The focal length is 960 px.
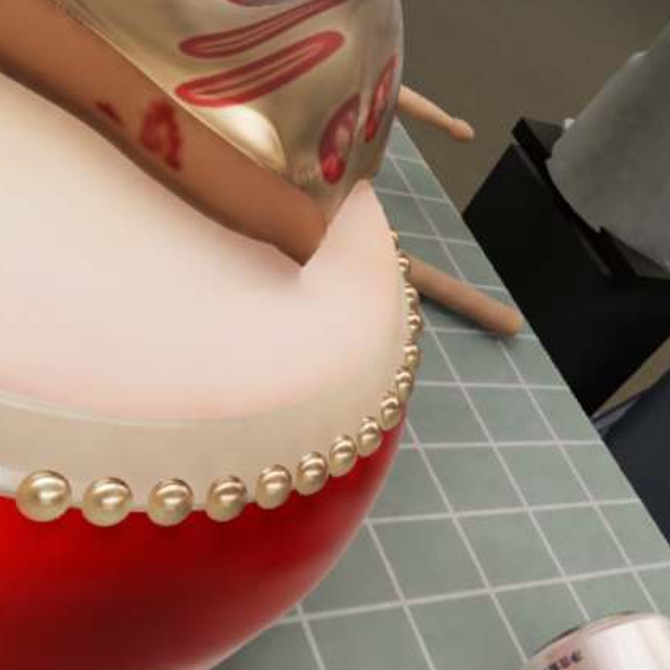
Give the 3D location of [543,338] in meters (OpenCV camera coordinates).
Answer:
(0.155, 0.005, 0.711)

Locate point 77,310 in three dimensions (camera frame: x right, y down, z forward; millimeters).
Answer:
(-54, -4, 207)

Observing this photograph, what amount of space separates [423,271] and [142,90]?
30.2 cm

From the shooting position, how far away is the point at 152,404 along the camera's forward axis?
0.197 meters

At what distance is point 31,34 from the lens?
0.243m

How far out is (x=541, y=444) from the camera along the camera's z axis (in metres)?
0.492

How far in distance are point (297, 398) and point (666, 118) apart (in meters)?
0.515

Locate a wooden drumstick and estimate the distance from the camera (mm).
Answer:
[449,286], 526 mm

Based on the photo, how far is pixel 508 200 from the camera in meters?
0.748

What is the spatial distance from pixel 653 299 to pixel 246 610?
22.28 inches

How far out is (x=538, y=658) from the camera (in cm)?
33.1

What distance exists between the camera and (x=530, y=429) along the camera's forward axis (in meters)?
0.496

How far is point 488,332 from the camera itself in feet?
1.781

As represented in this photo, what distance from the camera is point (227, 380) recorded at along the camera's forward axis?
0.213 meters

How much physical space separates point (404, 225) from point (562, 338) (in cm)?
19.8
